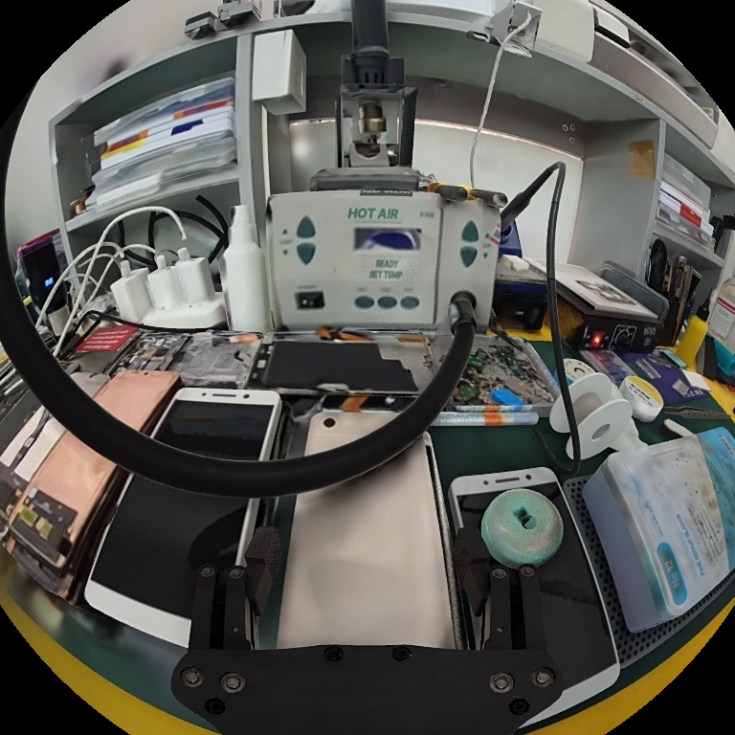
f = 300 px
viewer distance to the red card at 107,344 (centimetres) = 24.8
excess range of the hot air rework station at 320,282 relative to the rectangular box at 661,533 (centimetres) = 16.0
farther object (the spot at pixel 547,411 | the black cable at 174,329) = black cable at 174,329
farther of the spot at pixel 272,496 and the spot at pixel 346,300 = spot at pixel 346,300
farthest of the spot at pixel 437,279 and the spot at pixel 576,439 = spot at pixel 437,279
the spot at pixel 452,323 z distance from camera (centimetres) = 23.2
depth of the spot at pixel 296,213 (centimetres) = 21.2
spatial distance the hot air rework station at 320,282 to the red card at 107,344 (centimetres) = 25.4
